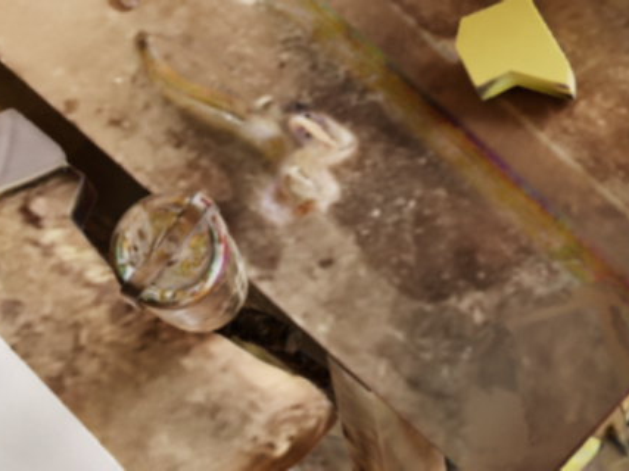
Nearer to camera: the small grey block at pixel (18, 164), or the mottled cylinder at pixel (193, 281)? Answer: the mottled cylinder
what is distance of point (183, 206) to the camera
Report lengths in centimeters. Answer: approximately 93.4 centimetres
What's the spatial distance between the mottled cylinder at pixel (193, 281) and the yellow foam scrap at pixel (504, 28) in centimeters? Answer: approximately 31.5 centimetres
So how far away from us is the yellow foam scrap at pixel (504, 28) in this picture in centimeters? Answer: approximately 104.3 centimetres
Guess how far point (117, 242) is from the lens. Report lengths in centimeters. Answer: approximately 93.1 centimetres
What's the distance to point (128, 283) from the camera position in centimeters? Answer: approximately 92.0 centimetres
